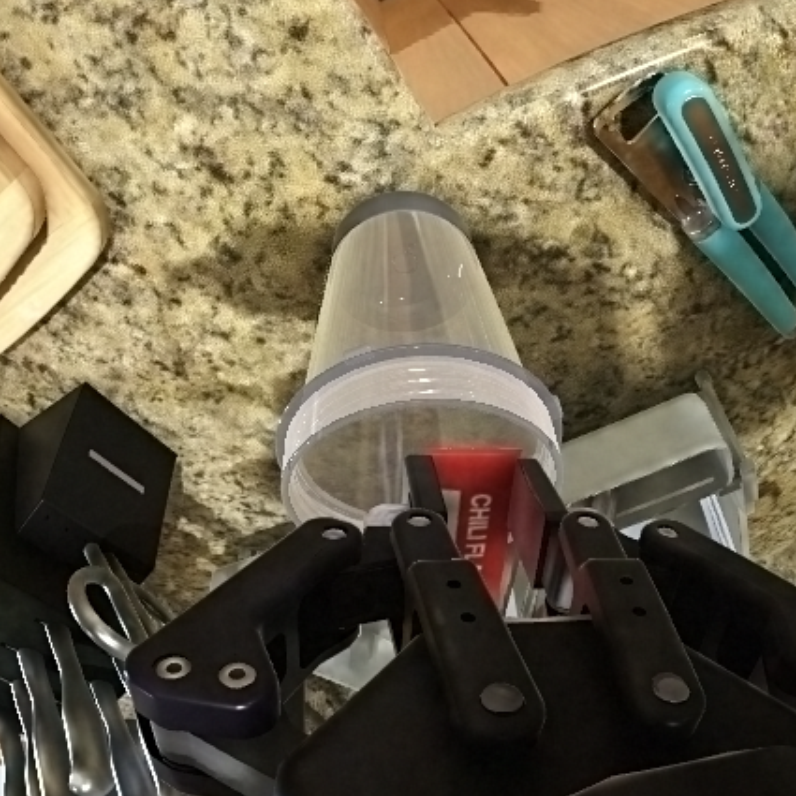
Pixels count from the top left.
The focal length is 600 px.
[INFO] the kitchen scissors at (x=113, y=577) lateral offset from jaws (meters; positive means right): -0.175
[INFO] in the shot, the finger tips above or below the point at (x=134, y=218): below
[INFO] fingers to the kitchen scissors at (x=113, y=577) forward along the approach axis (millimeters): 108
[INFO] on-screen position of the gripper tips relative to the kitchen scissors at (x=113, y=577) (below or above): above
